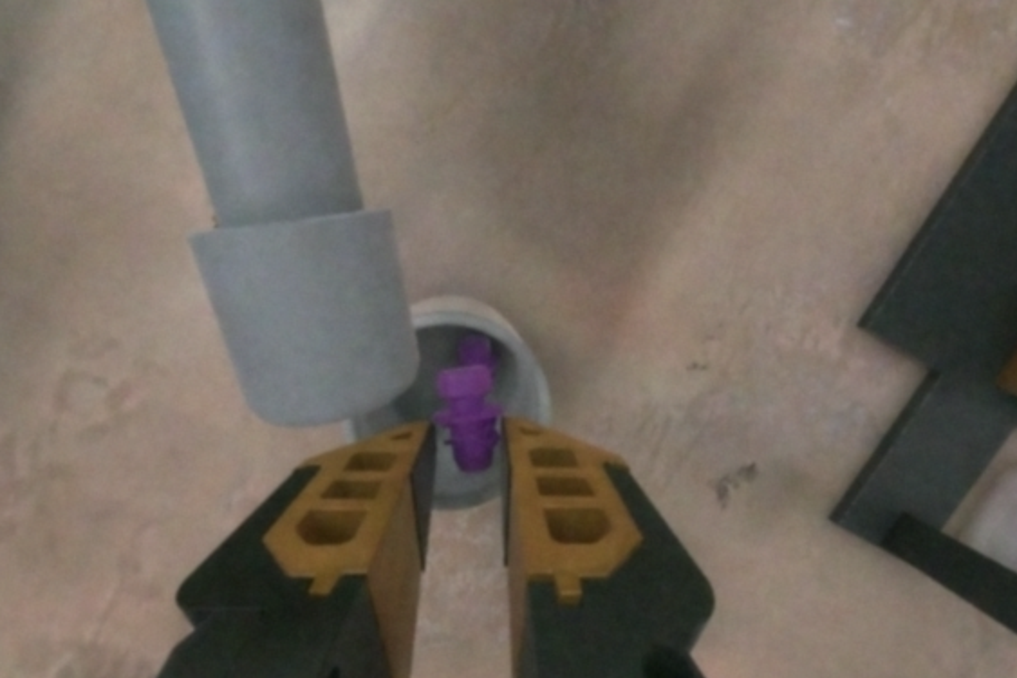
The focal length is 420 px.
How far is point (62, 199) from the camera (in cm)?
19.5
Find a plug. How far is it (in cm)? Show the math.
Pixel: (466, 393)
Edges: (467, 367), (467, 471)
Apparent size = 471 - 367 = 104 px
Actual size ≈ 2.9 cm
Depth = focal length · actual size / apparent size = 420 · 2.9 / 104 = 11.7 cm
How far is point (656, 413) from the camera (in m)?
0.232
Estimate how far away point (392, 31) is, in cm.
19.4
